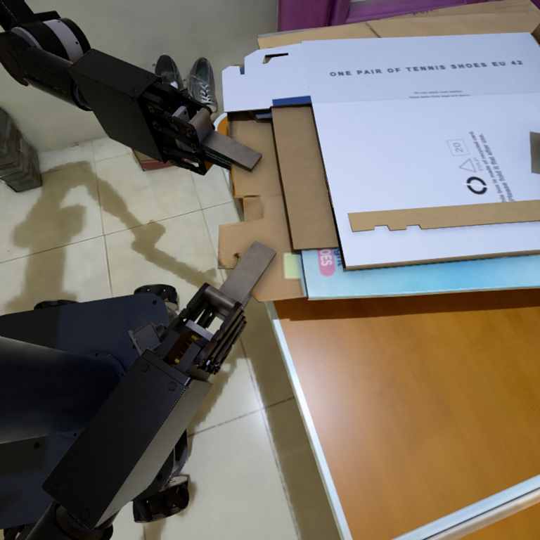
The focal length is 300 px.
<question>I need to know: is point (138, 105) over 70 centimetres from the camera? (Y/N)</question>
<answer>N.</answer>
<question>How much more remote from the camera is the grey paving block at (25, 161) than point (368, 34) (cm)? Digits only.</question>
<answer>74.2</answer>
<question>Tell me how far into the scene the white shoe box at (432, 157) sits, measured from the camera. In cm, please. Digits only.</question>
<answer>31.1</answer>
<question>Relative to the camera, is point (384, 405) nearer than point (8, 258)? (Y/N)</question>
<answer>Y.</answer>
<question>how far apart the white shoe box at (432, 157) and the grey paving block at (25, 161)
In cm, please. Digits only.</question>
<answer>153.4</answer>
<question>So how far away from us is point (474, 325) in this picture (cm)? Digits only.</question>
<answer>36.5</answer>
